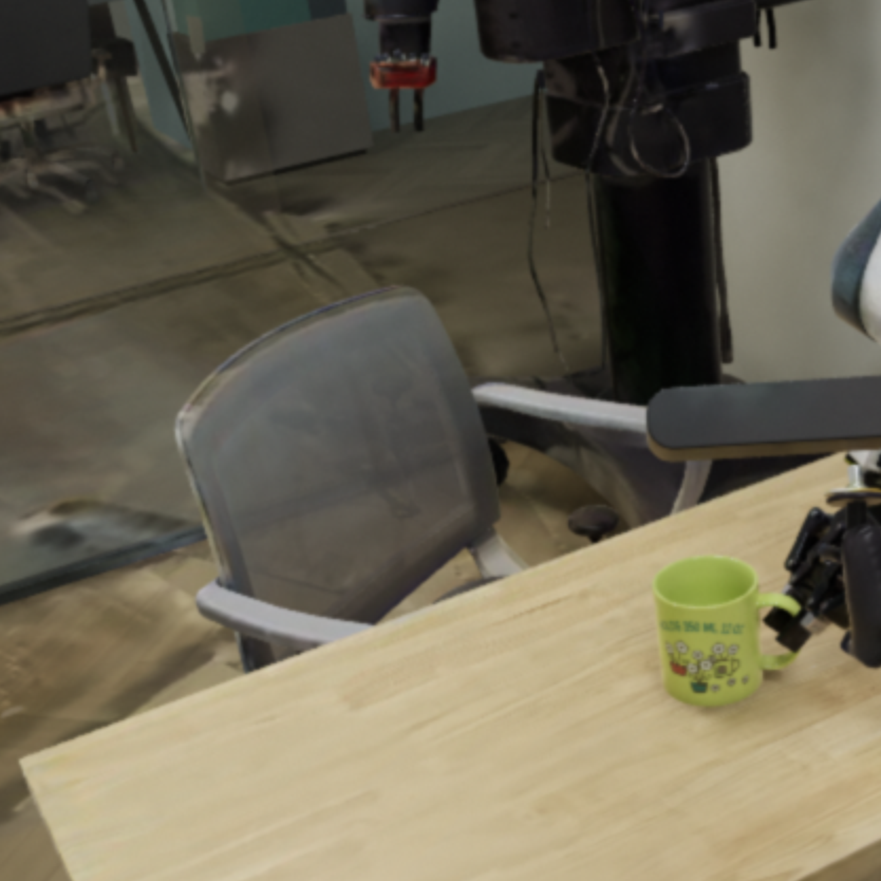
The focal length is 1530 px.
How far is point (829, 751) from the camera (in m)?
1.182
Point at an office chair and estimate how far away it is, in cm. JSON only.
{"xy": [366, 510], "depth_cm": 184.3}
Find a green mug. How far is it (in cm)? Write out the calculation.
Position in the image: (694, 632)
Endpoints: (726, 555), (726, 705)
Size in the image = 705 - 555 = 150 px
Actual size ≈ 12.4 cm
Depth = focal length × actual size / size in the image = 1530 × 12.4 / 150 = 126.5 cm
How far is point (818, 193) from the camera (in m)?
2.921
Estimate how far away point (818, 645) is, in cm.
131.3
